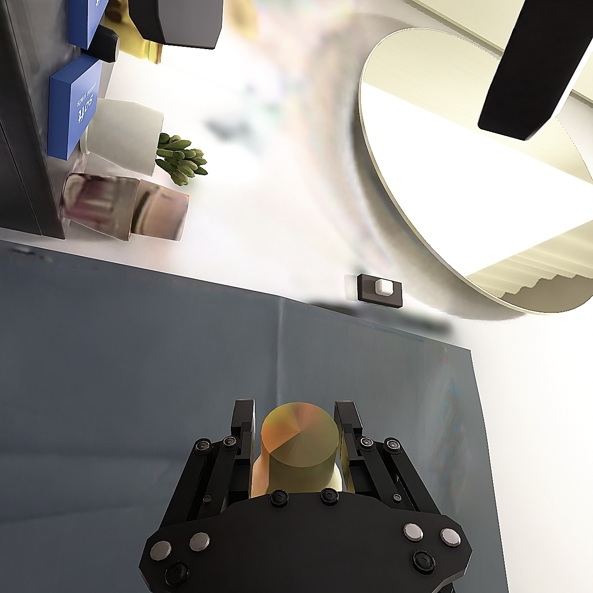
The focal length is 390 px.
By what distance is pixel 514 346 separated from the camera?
649 mm

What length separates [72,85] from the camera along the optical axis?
26.9 cm

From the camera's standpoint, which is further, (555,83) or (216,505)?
(216,505)

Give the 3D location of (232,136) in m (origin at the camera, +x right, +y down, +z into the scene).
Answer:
(-0.090, -0.225, 0.550)

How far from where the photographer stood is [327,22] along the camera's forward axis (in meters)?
0.728

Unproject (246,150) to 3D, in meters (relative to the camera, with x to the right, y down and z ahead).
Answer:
(-0.071, -0.207, 0.551)

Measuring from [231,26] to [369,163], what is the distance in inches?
12.10

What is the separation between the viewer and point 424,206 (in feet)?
1.939

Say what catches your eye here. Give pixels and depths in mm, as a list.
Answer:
- pinkish cup (170,206): 399 mm
- brownish-pink cup (104,192): 369 mm
- white plant pot (114,140): 389 mm
- blue box (73,108): 285 mm

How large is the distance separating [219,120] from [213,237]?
186mm

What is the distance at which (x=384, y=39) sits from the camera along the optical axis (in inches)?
27.43

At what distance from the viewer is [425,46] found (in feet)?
2.452

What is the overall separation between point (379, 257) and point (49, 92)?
1.455 ft

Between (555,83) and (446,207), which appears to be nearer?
(555,83)

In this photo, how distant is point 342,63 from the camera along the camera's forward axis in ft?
2.315

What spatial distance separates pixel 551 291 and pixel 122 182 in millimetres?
665

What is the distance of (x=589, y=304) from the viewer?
78.3 centimetres

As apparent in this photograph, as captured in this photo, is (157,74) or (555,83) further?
(157,74)
